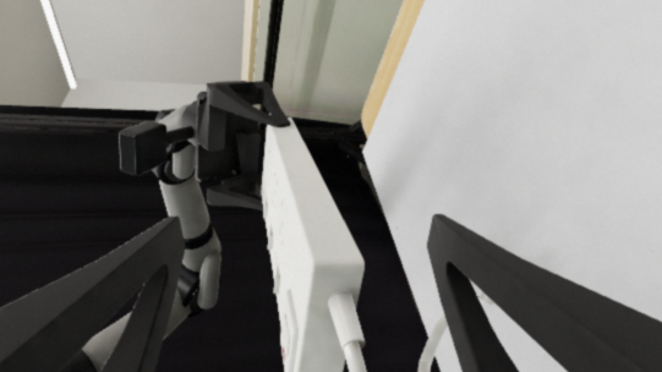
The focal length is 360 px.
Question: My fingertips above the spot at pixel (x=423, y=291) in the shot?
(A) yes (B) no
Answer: (A) yes

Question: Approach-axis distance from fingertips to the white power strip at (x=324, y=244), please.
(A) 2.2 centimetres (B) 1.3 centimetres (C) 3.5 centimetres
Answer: (C) 3.5 centimetres

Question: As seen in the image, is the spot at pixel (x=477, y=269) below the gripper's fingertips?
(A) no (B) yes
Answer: (B) yes

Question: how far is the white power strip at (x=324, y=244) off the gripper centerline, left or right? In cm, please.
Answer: 1.0 centimetres to the right.

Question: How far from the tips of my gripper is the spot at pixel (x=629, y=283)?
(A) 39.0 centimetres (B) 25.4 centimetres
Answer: (B) 25.4 centimetres

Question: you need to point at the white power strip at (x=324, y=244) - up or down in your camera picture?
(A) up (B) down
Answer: (B) down

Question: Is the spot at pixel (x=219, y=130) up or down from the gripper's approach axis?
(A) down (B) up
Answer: (A) down

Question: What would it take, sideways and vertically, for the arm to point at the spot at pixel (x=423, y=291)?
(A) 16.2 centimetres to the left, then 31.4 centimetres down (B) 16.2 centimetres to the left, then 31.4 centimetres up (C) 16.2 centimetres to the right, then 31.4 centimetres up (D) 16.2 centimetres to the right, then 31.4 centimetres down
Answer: (D) 16.2 centimetres to the right, then 31.4 centimetres down

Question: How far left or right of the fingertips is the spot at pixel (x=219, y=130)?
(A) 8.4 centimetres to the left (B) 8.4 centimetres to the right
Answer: (A) 8.4 centimetres to the left

